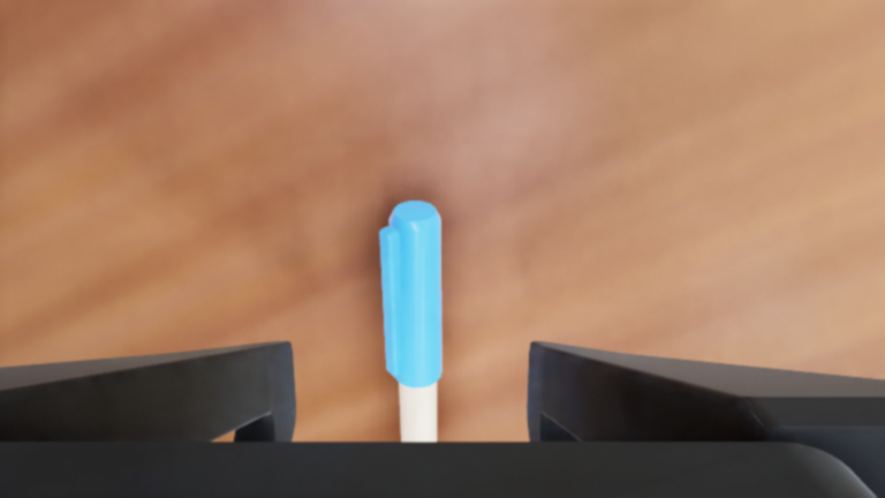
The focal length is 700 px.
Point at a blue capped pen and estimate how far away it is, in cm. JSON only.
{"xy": [405, 352], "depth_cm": 13.2}
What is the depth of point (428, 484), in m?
0.035
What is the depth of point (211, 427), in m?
0.079
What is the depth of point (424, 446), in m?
0.037
